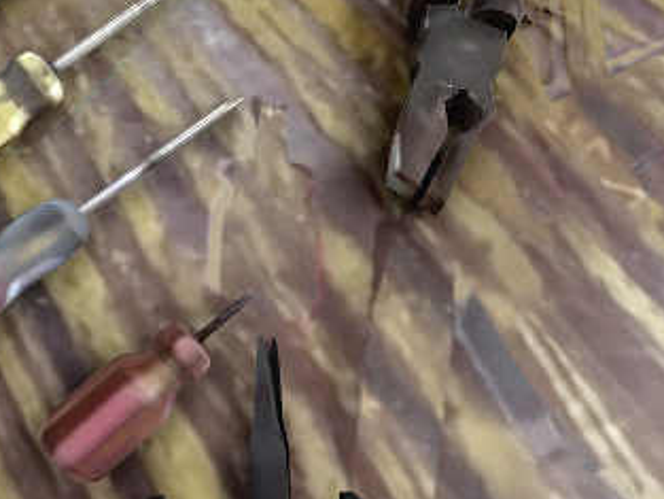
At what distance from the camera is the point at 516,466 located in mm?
157

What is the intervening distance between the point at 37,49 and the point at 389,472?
0.189m

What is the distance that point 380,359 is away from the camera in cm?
16.0

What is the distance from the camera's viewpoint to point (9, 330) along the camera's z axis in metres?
0.144

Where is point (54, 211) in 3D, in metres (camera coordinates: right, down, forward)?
(-0.085, -0.011, 0.141)

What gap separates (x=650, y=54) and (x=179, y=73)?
0.557 ft

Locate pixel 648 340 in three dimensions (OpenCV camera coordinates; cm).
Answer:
(9.1, 2.8, 17.5)

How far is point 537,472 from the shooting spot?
0.516ft

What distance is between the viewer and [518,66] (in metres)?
0.202

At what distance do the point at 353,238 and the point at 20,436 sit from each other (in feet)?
0.392

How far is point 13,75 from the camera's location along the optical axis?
0.494 ft

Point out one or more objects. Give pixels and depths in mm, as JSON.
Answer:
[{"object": "pliers", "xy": [459, 60], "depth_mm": 182}, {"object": "black tweezers", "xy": [270, 489], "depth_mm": 138}, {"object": "stubby red screwdriver", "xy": [128, 406], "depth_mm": 124}]

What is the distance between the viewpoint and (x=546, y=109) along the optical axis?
197mm

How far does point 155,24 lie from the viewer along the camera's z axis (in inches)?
7.34

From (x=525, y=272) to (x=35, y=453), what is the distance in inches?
6.31
